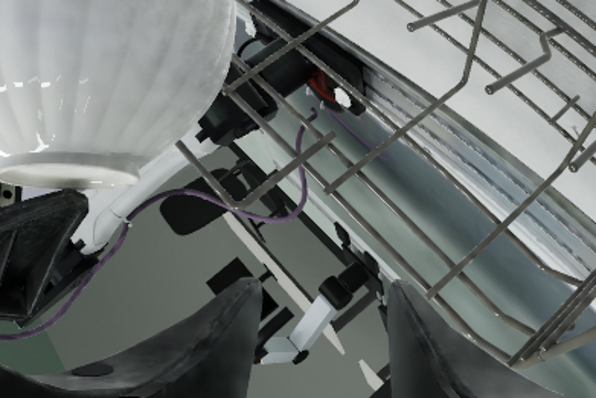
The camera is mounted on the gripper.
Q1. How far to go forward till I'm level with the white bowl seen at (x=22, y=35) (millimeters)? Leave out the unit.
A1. 32

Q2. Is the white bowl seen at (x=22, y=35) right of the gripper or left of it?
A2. left

